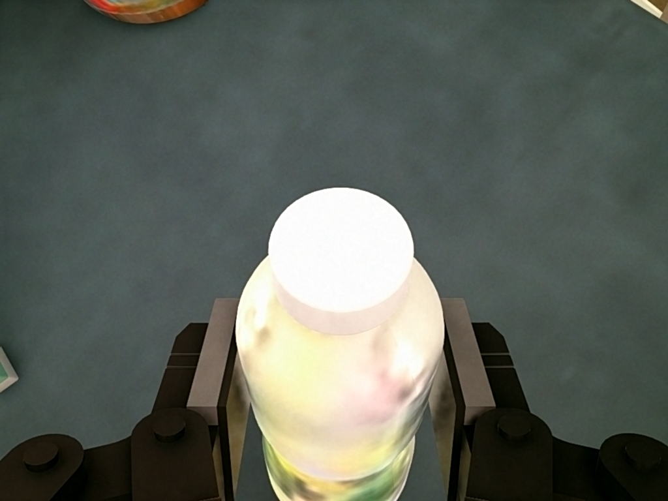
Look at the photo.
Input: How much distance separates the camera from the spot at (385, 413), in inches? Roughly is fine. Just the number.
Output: 5
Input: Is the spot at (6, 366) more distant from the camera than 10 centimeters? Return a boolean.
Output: True
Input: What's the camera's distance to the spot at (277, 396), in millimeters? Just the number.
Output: 132
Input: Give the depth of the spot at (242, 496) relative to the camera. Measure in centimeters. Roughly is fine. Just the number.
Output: 29
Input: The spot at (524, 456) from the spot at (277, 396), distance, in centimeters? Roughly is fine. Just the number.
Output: 4
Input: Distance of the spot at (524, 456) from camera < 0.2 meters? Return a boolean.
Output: True
